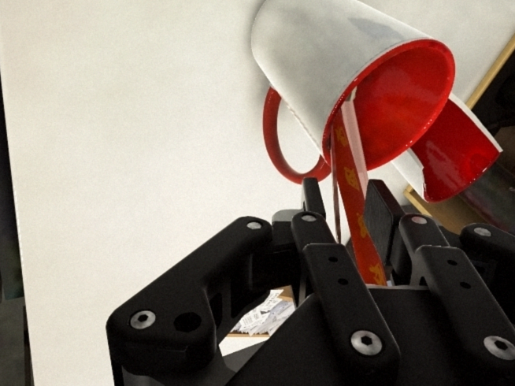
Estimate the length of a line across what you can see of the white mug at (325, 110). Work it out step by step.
Real size ≈ 12.0 cm
Edges: (291, 181), (375, 9)
Size in pixels = sqrt((375 - 291)^2 + (181 - 9)^2) = 191 px
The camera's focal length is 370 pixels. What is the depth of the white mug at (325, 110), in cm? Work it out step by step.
Distance from the camera = focal length * real size / size in pixels = 370 * 12.0 / 191 = 23.2 cm
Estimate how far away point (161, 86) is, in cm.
26.2
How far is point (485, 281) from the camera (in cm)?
11.9
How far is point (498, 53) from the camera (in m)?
0.431
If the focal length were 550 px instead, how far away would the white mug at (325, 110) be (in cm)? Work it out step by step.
Distance from the camera = focal length * real size / size in pixels = 550 * 12.0 / 191 = 34.6 cm
